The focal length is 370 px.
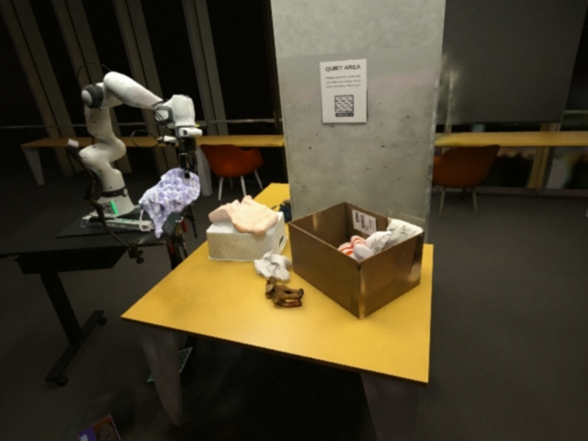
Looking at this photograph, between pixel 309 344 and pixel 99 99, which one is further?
pixel 99 99

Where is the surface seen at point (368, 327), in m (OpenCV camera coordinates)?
(0.287, 0.410, 1.409)

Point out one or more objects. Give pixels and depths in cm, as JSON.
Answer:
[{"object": "white basket", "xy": [224, 245], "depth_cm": 191.7}, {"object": "brown plush moose", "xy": [279, 289], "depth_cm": 159.1}, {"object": "light pink cloth", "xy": [264, 218], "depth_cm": 187.8}, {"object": "white towel", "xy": [274, 262], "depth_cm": 176.6}, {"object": "cardboard box", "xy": [344, 281], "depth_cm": 144.7}, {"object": "checkered cloth", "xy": [163, 199], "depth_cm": 147.0}]

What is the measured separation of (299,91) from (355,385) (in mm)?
1619

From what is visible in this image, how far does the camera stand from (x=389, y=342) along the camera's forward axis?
1332 mm

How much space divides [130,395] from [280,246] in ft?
4.06

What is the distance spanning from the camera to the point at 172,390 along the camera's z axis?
1.79m

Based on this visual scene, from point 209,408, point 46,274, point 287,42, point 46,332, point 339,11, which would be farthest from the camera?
point 46,332

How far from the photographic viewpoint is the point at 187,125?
1.54m

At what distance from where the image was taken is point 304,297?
1610 mm

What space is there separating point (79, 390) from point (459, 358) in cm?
226.4

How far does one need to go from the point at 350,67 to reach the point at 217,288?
1198 mm

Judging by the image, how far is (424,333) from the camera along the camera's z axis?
135.6 centimetres

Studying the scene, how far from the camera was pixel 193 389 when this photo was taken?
2.13m

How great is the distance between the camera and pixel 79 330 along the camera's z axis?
2.43 m

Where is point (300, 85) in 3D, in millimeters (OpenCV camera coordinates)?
(34, -663, 1811)

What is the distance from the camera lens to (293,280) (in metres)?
1.73

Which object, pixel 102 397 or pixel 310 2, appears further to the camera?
pixel 102 397
